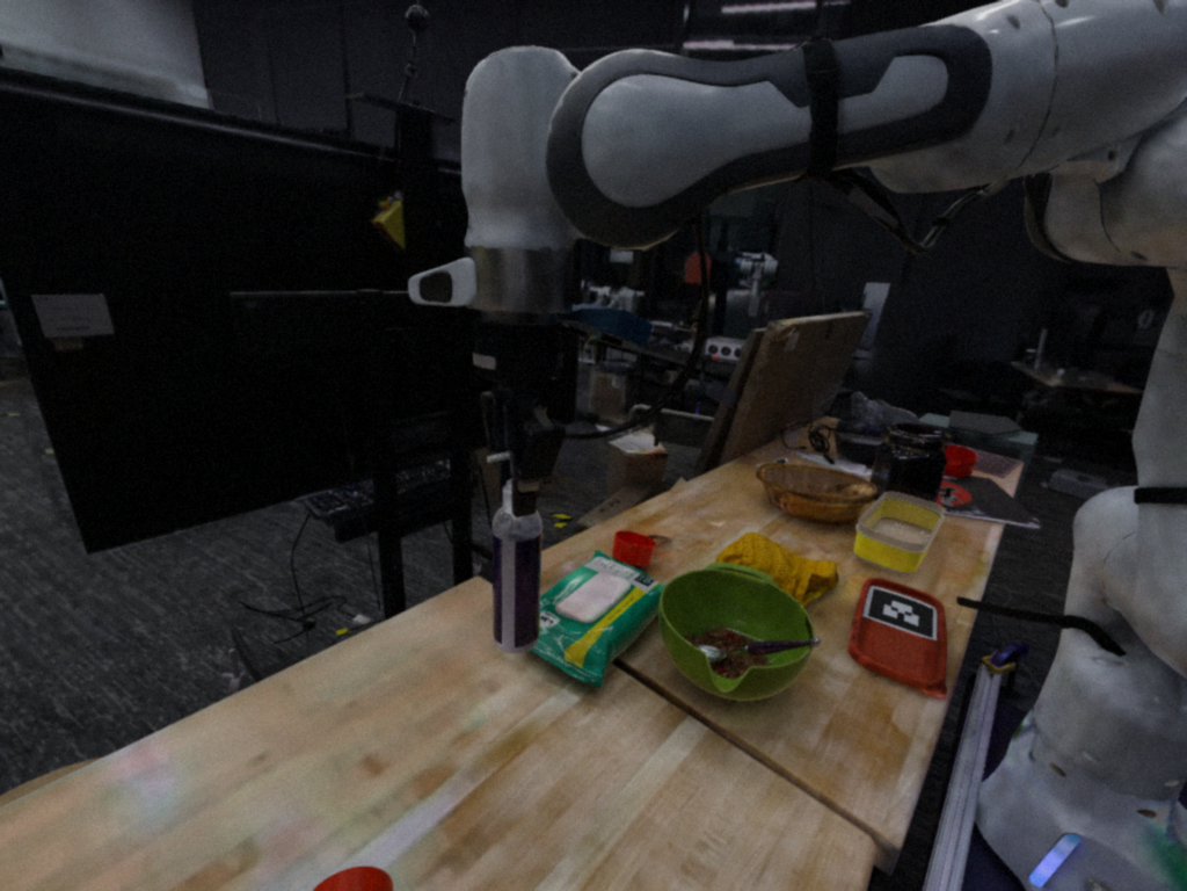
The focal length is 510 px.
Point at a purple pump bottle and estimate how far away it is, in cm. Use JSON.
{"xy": [524, 622], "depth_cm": 51.1}
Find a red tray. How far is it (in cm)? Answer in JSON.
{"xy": [893, 645], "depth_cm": 72.7}
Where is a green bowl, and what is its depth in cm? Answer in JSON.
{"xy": [696, 613], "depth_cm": 72.4}
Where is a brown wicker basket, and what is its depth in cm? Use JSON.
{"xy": [830, 489], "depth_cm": 114.8}
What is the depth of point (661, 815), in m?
0.484
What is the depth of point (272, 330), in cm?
119.3
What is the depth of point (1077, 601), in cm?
50.8
